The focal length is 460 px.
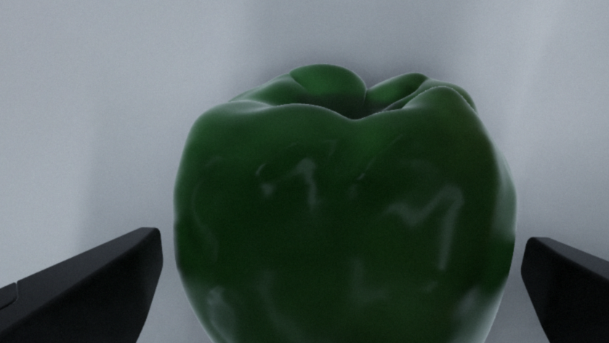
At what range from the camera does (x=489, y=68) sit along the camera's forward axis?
0.14 meters

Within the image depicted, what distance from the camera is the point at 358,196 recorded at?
3.11 inches

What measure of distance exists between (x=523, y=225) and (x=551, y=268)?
5.1 cm

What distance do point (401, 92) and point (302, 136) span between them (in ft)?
0.15

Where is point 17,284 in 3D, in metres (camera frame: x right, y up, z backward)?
(-0.046, -0.018, -0.074)

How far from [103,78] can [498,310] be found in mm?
160

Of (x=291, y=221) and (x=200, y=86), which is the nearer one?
(x=291, y=221)

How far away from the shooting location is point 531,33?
0.445ft

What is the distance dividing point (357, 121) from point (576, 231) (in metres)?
0.10

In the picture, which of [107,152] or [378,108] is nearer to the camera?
[378,108]

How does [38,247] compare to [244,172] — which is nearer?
[244,172]

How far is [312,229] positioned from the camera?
0.08 m

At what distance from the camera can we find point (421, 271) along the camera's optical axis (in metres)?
0.08

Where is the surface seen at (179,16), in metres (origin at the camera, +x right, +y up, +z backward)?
(-0.043, 0.053, -0.161)

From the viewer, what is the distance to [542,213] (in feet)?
0.47

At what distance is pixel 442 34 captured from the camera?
0.464ft

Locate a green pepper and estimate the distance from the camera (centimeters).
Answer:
(384, 309), 8.4 centimeters

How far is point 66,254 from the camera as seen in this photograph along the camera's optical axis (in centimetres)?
18.9
